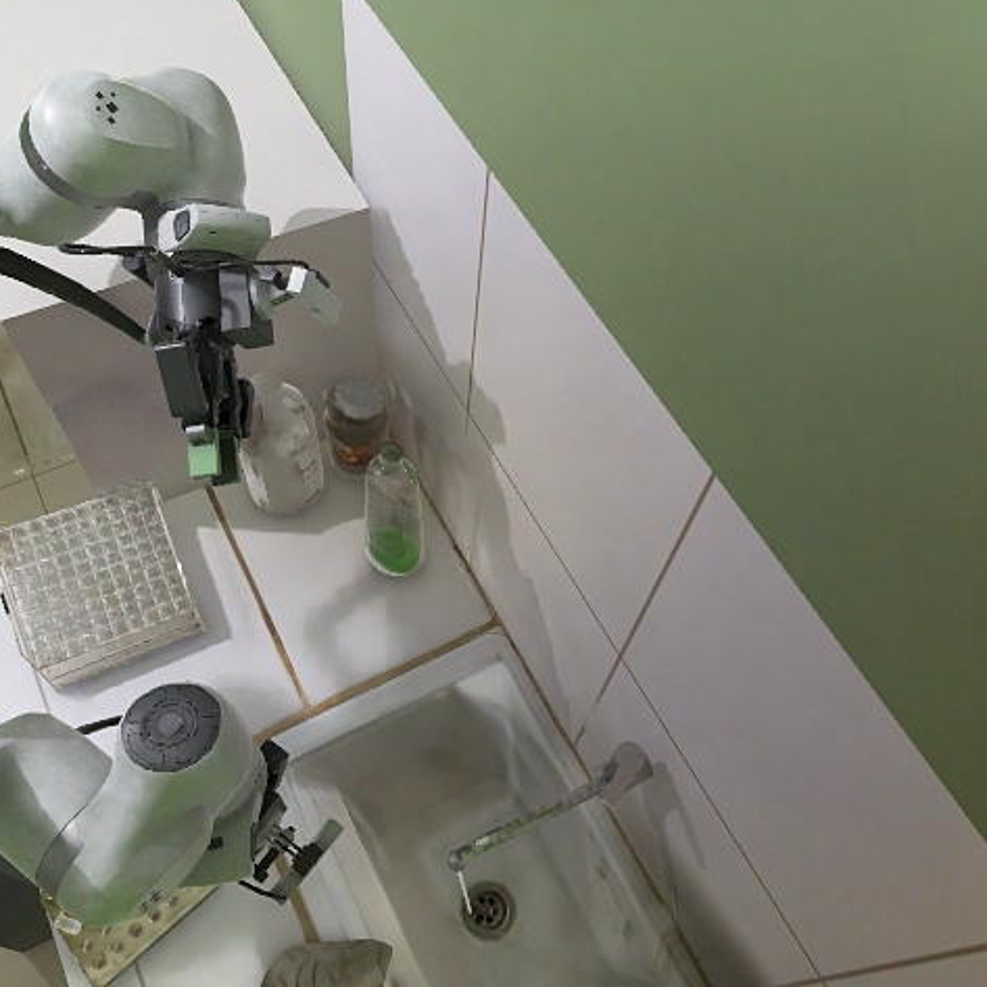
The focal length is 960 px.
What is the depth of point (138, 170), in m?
0.766
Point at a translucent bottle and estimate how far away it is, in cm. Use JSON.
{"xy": [289, 449], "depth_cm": 113.4}
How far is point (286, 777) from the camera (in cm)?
109.5
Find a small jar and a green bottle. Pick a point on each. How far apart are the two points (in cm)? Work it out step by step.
Small jar: at (359, 453), depth ≈ 123.4 cm
Green bottle: at (405, 543), depth ≈ 115.3 cm
Difference across the image ≈ 12.9 cm
Depth difference = 123.4 − 115.3 = 8.1 cm
Straight-line distance = √(difference across the image² + depth difference²) = √(12.9² + 8.1²) = 15.2 cm
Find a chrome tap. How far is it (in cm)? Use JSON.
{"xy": [627, 754], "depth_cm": 85.4}
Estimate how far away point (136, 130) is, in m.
0.755
